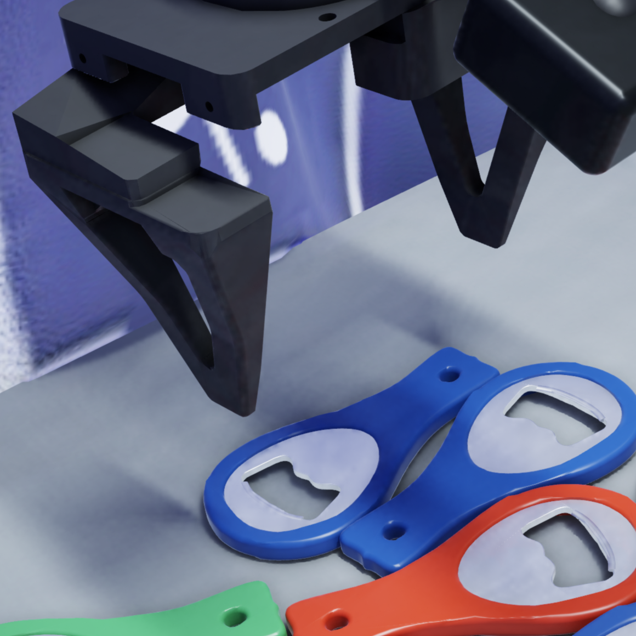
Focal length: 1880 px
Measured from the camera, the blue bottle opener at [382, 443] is 50.9 centimetres away.
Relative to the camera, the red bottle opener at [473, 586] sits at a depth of 45.9 centimetres.
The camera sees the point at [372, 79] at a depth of 43.1 centimetres.
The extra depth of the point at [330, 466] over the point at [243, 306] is 8.4 centimetres.
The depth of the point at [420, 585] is 46.1 centimetres.
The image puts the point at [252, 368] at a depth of 44.5 centimetres.
